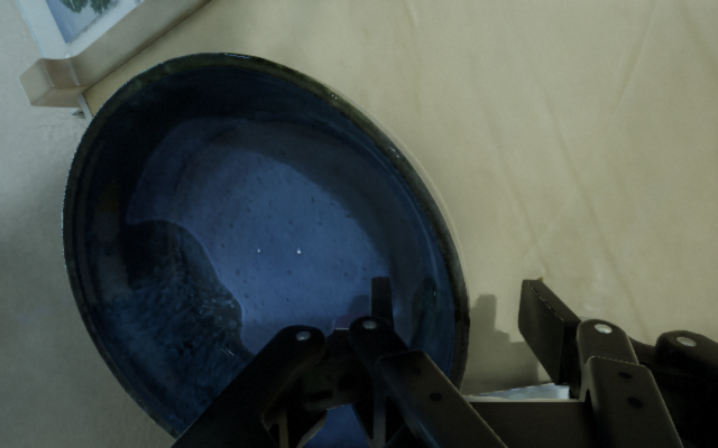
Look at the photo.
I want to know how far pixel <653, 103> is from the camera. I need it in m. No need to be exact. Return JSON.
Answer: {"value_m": 0.16}
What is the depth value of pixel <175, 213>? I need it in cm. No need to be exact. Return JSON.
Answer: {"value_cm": 22}
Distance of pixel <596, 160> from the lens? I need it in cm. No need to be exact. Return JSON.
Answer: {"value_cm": 17}
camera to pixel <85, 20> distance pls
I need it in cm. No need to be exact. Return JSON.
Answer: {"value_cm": 35}
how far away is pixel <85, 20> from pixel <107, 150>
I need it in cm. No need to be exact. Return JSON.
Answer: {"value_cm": 25}
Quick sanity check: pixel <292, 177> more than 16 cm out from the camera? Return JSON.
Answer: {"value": true}
